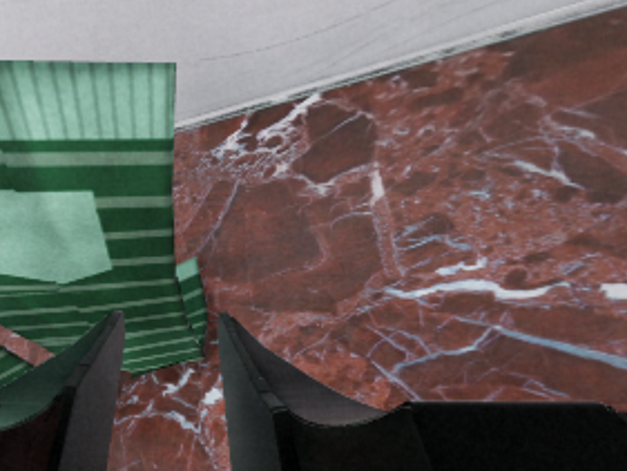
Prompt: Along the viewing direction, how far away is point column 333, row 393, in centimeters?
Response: ~8.3 centimeters.

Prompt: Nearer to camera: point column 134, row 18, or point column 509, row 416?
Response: Point column 509, row 416.

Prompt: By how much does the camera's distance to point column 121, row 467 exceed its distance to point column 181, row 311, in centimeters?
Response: ~9.0 centimeters.

